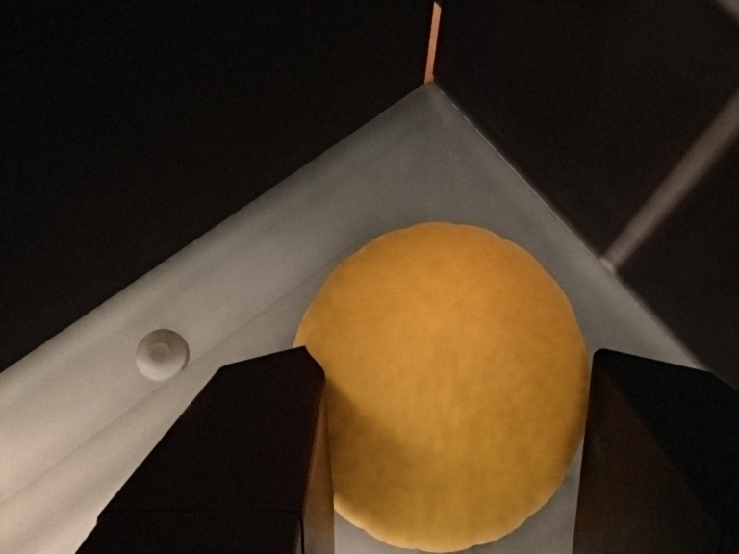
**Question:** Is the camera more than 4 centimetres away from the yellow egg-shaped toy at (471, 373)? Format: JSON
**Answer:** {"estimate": true}

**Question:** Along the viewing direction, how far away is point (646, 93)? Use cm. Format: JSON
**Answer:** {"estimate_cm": 7.8}

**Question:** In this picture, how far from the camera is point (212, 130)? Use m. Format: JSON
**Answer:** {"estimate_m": 0.088}

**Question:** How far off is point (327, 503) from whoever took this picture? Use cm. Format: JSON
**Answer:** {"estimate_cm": 6.2}

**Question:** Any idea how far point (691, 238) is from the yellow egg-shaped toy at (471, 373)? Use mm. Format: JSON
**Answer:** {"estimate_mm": 46}

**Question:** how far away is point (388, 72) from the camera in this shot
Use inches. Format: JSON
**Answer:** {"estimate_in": 4.1}

